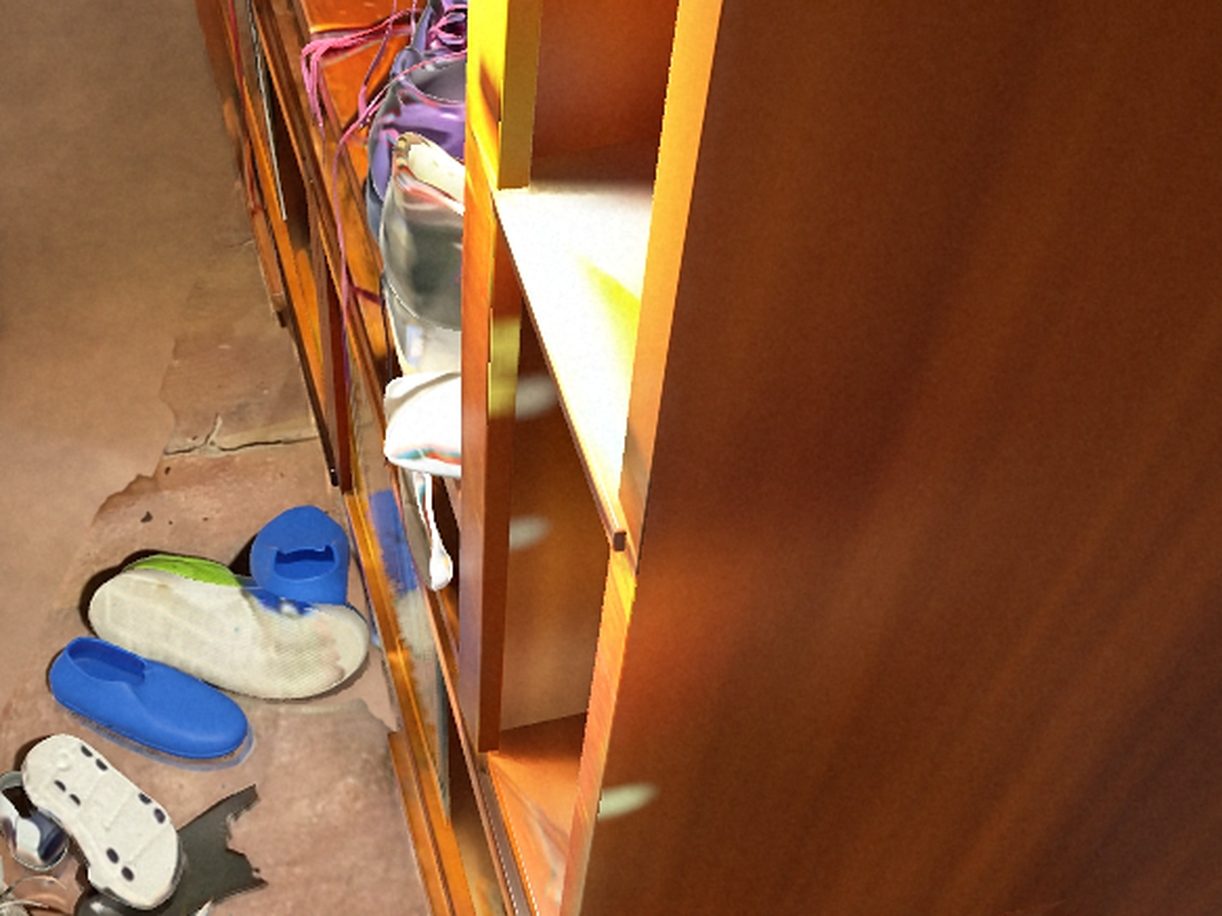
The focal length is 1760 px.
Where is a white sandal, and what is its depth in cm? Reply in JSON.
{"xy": [78, 793], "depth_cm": 158.1}
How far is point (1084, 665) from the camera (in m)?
0.749
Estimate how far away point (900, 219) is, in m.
0.466
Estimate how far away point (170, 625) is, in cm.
165.9
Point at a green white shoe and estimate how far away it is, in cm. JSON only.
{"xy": [200, 596], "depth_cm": 164.5}
